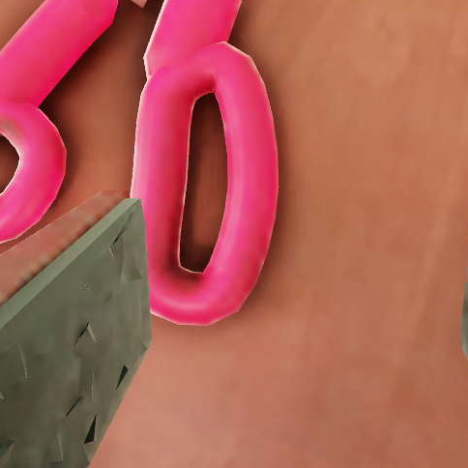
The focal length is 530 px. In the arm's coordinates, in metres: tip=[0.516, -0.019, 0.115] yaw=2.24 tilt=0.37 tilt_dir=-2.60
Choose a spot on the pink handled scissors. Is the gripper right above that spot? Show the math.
Pink handled scissors: at (160, 155)
Spot straight below the gripper: (293, 259)
Error right in the image ≈ -0.033 m
Error up in the image ≈ 0.026 m
Image right, in the arm's axes = (cos(yaw), sin(yaw)) = (cos(2.24), sin(2.24)) = (-0.620, 0.784)
Image up, in the arm's axes = (-sin(yaw), cos(yaw)) = (-0.784, -0.620)
Move = error right × image right + error up × image up = -0.033 × (-0.620, 0.784) + 0.026 × (-0.784, -0.620) = (0.000, -0.042) m
Goal = tip + move = (0.516, -0.019) + (0.000, -0.042) = (0.516, -0.061) m
Distance to move = √(0.000² + (-0.042)²) = 0.042 m
Lined up (within 0.02 m)? 0.042 ≥ 0.02, so no
